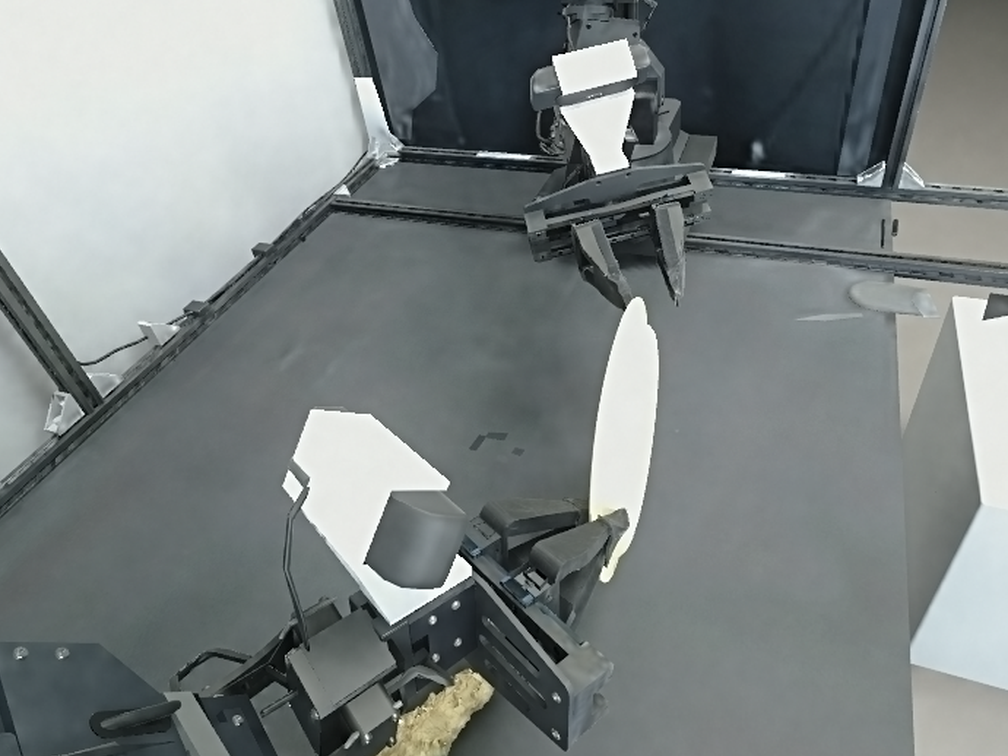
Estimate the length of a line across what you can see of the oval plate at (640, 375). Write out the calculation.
True size ≈ 17.9 cm
Opposite edges: (605, 581), (641, 298)
Size in pixels = √((641 - 605)² + (581 - 298)²) = 285 px
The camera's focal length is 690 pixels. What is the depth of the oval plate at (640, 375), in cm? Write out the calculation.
Distance = focal length × true size / size in pixels = 690 × 17.9 / 285 = 43.3 cm
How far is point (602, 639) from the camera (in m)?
0.481
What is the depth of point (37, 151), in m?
0.641
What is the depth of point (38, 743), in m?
0.191
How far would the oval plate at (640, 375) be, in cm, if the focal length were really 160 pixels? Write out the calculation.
Distance = focal length × true size / size in pixels = 160 × 17.9 / 285 = 10.0 cm
